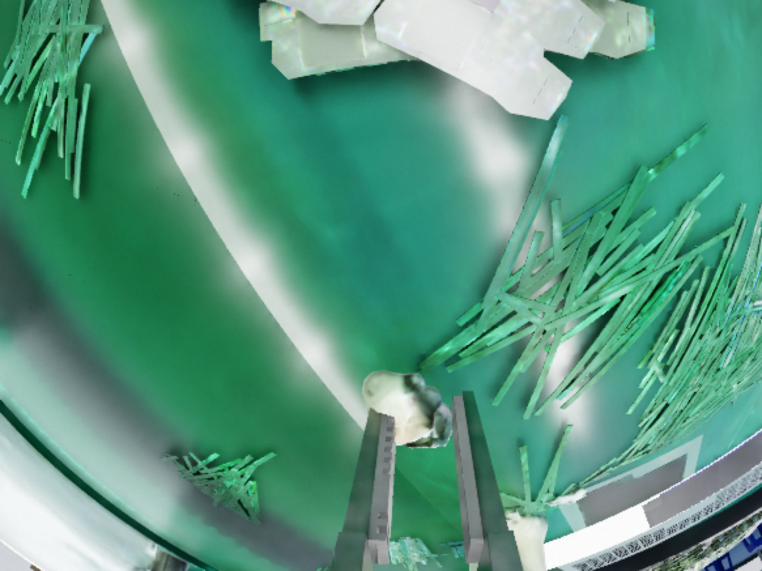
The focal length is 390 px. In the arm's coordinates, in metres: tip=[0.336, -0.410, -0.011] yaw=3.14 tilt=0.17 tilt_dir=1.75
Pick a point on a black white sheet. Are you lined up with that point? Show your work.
Black white sheet: at (575, 549)
Going straight down, the gripper lands at: (419, 330)
Gap right in the image ≈ 0.163 m
Gap up in the image ≈ -0.309 m
Image right, in the arm's axes = (cos(yaw), sin(yaw)) = (cos(3.14), sin(3.14)) = (-1.000, 0.002)
Image up, in the arm's axes = (-sin(yaw), cos(yaw)) = (-0.002, -1.000)
Move = gap right · image right + gap up · image up = 0.163 · (-1.000, 0.002) + (-0.309) · (-0.002, -1.000) = (-0.162, 0.309) m
New position = tip + move = (0.336, -0.410) + (-0.162, 0.309) = (0.174, -0.101) m
Distance to move = √((-0.162)² + 0.309²) = 0.349 m
Lined up (within 0.02 m)? 0.349 ≥ 0.02, so no
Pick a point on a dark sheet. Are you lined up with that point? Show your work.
Dark sheet: at (652, 477)
Going straight down, the gripper lands at: (419, 330)
Gap right in the image ≈ 0.186 m
Gap up in the image ≈ -0.165 m
Image right, in the arm's axes = (cos(yaw), sin(yaw)) = (cos(3.14), sin(3.14)) = (-1.000, 0.002)
Image up, in the arm's axes = (-sin(yaw), cos(yaw)) = (-0.002, -1.000)
Move = gap right · image right + gap up · image up = 0.186 · (-1.000, 0.002) + (-0.165) · (-0.002, -1.000) = (-0.186, 0.165) m
New position = tip + move = (0.336, -0.410) + (-0.186, 0.165) = (0.150, -0.245) m
Distance to move = √((-0.186)² + 0.165²) = 0.249 m
Lined up (within 0.02 m)? 0.249 ≥ 0.02, so no
